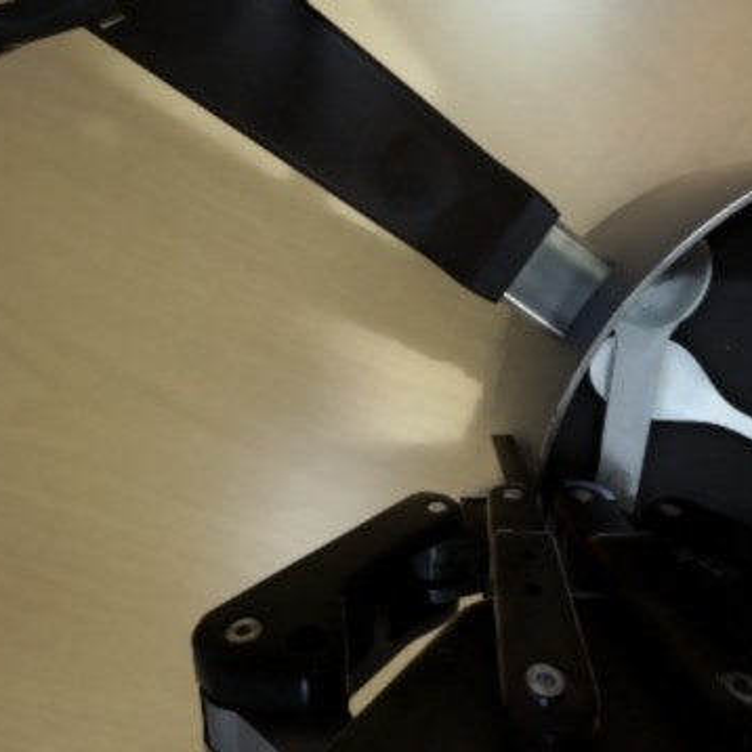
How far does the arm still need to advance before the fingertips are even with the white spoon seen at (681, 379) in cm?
About 5.1 centimeters
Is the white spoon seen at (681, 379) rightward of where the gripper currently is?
Yes
